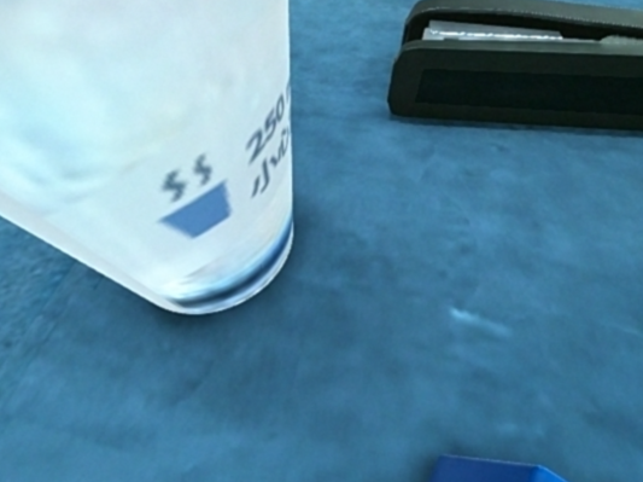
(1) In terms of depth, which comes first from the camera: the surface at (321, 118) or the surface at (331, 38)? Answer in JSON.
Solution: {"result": "surface at (321, 118)"}
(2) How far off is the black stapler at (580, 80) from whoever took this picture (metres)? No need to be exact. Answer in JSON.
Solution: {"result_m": 0.11}
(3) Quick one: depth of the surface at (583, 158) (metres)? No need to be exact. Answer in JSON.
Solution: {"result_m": 0.12}
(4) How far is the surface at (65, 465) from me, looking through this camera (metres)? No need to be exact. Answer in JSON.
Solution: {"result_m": 0.07}
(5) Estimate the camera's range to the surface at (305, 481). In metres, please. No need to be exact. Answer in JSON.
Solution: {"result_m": 0.07}
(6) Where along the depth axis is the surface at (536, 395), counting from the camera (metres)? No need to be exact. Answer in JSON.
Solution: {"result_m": 0.08}
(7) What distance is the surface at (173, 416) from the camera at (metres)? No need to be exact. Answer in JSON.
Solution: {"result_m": 0.07}
